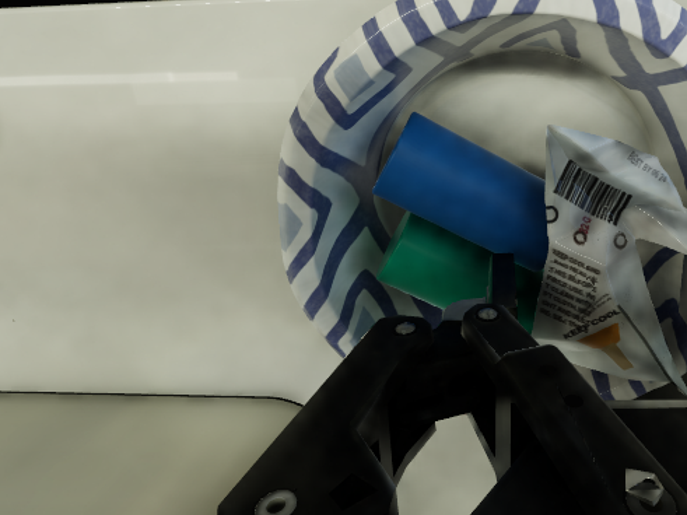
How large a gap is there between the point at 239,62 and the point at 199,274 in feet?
0.325

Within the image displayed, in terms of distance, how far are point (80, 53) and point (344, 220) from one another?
12.4 centimetres

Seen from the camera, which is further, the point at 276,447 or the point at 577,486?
the point at 276,447

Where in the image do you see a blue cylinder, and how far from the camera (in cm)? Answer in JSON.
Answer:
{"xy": [469, 198], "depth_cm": 15.2}

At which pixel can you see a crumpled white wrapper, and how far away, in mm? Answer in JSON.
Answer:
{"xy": [633, 198], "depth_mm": 138}

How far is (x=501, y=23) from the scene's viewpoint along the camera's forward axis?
124 mm

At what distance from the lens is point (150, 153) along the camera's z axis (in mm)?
235

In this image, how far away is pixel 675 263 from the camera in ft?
0.519

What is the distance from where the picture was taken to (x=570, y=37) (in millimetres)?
129

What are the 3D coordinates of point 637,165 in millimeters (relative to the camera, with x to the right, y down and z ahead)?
(85, -26, 134)

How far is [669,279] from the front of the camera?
0.160 m

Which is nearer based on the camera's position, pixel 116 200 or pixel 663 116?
pixel 663 116

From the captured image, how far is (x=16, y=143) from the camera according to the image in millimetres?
256

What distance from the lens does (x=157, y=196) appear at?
0.802 ft

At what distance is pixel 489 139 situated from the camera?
0.555ft

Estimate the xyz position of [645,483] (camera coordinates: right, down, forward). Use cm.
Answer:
(4.0, 3.0, 6.4)

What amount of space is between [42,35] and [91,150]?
0.045 metres

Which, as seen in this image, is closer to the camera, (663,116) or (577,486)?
(577,486)

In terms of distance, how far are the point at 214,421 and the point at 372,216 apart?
0.450 feet
